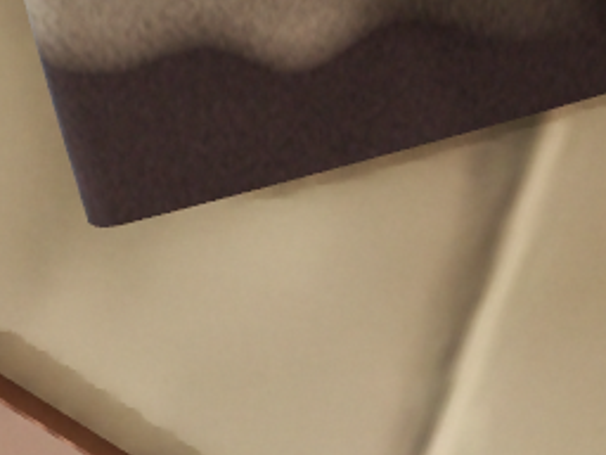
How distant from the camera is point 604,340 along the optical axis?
0.131 m

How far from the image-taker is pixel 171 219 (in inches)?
4.93

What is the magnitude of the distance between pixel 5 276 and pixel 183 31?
0.105ft

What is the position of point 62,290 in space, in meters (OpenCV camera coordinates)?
(-0.021, 0.006, 0.129)

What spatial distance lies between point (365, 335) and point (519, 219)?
1.8 centimetres

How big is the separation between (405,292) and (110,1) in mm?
38

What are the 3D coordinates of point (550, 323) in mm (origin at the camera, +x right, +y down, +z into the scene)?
(22, 9, 130)

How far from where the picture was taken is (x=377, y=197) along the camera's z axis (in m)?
0.124

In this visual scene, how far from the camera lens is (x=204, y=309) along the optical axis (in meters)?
0.130

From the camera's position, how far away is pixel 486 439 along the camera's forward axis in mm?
138

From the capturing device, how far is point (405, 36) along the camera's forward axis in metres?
0.111

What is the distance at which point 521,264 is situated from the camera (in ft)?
0.417

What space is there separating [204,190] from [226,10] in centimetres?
1.6

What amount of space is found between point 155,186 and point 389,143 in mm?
19

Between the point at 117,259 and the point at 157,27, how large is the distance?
0.026 m

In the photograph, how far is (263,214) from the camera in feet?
0.410

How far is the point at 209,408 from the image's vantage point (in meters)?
0.136

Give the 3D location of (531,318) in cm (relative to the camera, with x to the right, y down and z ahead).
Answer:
(2.0, 0.8, 13.0)
